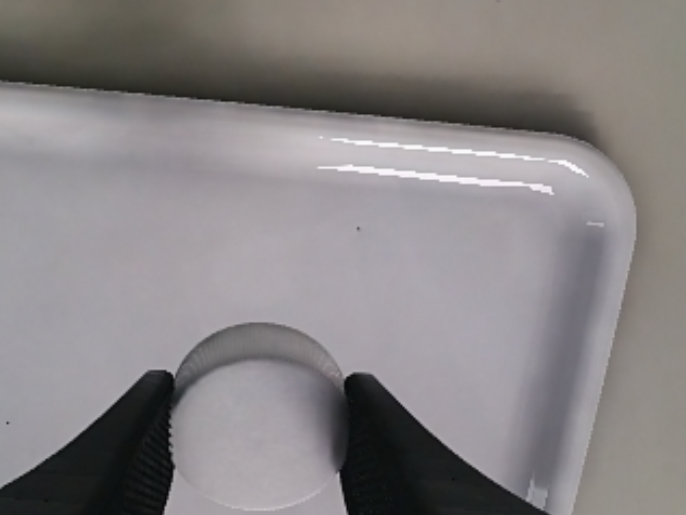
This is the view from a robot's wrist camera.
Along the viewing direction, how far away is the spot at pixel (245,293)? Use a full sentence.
From the viewpoint of this photo, the spot at pixel (245,293) is 17.3 cm away.

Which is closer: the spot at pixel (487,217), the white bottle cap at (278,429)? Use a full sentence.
Between the spot at pixel (487,217) and the white bottle cap at (278,429), the one closer to the camera is the white bottle cap at (278,429).

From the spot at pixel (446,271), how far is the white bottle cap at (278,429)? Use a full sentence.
The actual distance between the spot at pixel (446,271) and the white bottle cap at (278,429) is close to 9.0 cm.

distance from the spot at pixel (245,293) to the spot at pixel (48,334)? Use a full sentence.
The distance of the spot at pixel (245,293) from the spot at pixel (48,334) is about 6.6 cm.

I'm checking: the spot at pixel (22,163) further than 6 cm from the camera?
Yes

